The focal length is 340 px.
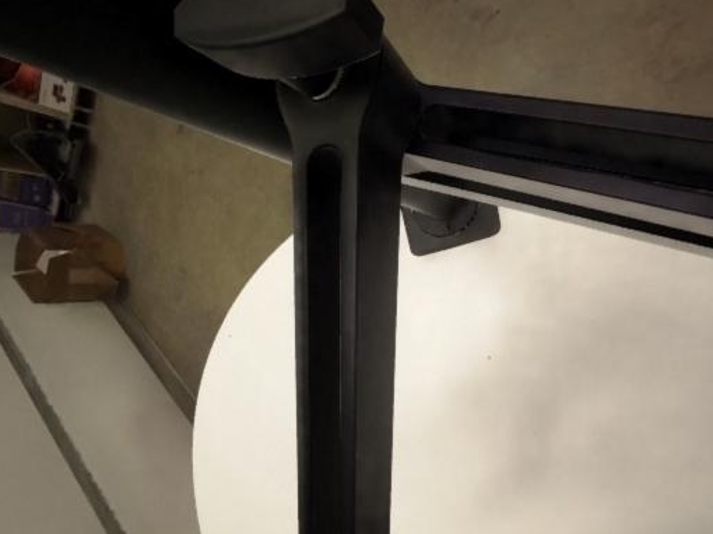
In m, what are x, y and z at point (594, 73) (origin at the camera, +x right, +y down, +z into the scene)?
(0.527, -0.412, 0.860)

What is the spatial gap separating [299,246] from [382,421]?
52mm

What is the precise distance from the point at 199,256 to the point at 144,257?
1.438ft

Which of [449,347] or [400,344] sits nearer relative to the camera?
[449,347]

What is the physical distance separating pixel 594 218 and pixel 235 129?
100mm

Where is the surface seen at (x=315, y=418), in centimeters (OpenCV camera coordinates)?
(-1.1, 4.0, 8.3)

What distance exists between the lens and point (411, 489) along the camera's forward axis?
32.1 cm

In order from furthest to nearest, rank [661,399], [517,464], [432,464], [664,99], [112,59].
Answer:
[664,99], [432,464], [517,464], [661,399], [112,59]

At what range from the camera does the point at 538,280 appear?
0.28 m

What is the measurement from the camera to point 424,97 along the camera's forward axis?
0.10 m

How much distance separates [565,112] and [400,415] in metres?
0.31

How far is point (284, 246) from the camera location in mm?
396

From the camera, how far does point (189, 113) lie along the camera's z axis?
0.09 m

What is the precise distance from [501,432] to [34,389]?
171.0cm

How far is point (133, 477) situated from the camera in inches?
45.97

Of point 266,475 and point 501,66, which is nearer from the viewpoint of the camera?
point 266,475

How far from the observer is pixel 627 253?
250mm

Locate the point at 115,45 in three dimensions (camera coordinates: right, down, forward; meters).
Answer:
(-0.043, -0.038, 0.066)

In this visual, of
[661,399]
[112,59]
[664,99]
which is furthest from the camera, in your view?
[664,99]

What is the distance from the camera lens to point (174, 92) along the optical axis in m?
0.08

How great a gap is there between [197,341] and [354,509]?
1.71 metres

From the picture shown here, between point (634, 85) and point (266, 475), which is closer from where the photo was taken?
point (266, 475)

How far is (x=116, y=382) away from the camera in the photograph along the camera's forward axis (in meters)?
1.45
